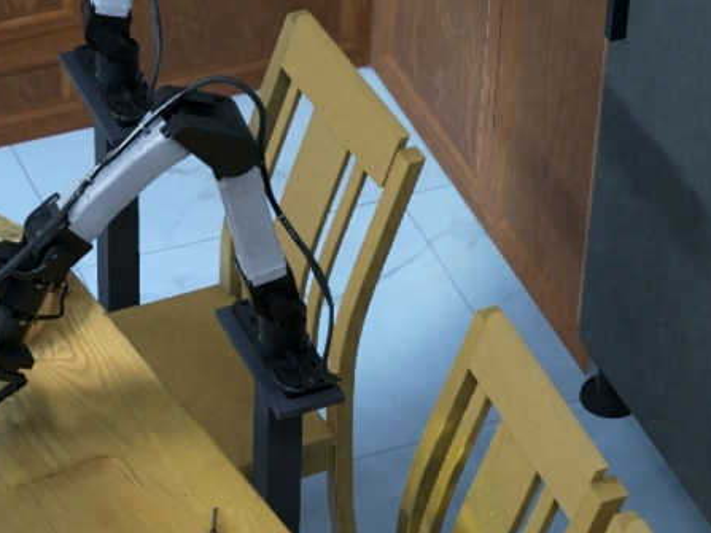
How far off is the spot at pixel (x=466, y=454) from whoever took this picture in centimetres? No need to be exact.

433 centimeters

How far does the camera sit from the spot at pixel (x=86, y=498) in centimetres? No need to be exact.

421 centimeters

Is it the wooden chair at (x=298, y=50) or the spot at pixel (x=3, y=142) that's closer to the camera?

The wooden chair at (x=298, y=50)

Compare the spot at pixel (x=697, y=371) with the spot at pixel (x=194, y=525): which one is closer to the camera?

The spot at pixel (x=194, y=525)

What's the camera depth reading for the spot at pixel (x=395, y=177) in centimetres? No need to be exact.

456 centimeters

